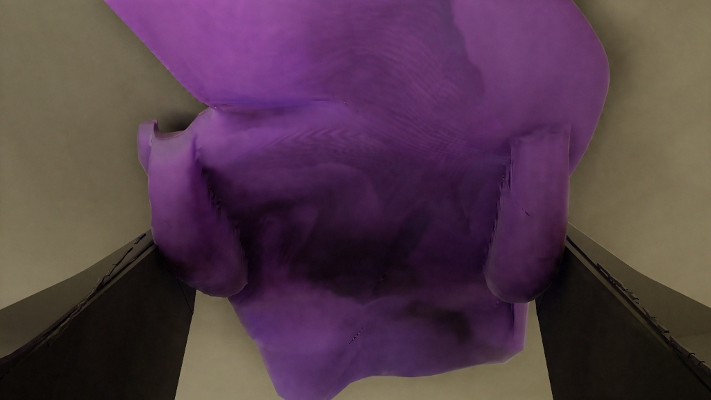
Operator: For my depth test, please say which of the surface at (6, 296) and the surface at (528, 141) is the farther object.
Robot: The surface at (6, 296).
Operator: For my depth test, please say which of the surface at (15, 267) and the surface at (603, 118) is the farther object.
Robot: The surface at (15, 267).
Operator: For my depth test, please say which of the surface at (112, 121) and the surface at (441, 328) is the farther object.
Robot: The surface at (441, 328).
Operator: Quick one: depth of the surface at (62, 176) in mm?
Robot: 154 millimetres.
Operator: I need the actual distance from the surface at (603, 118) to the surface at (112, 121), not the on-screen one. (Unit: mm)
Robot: 87 millimetres.
